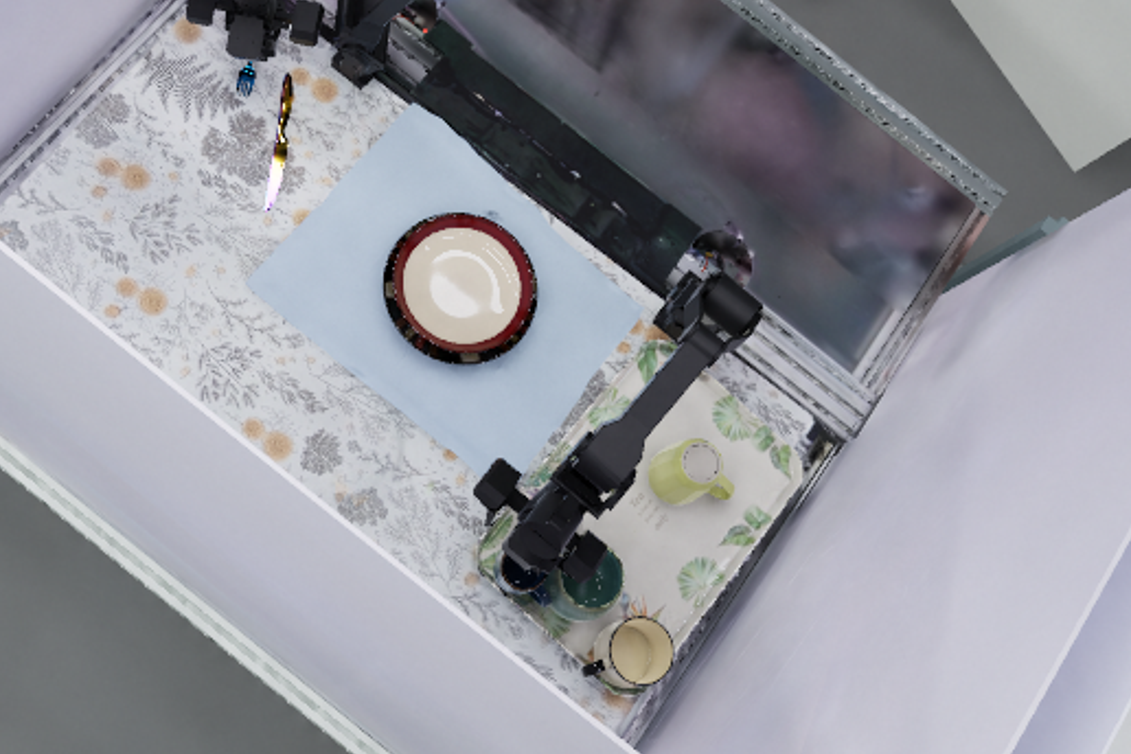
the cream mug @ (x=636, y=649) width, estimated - 0.11 m
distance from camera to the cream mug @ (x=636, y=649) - 2.16 m
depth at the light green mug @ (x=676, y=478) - 2.16 m
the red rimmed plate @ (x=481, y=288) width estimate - 0.20 m
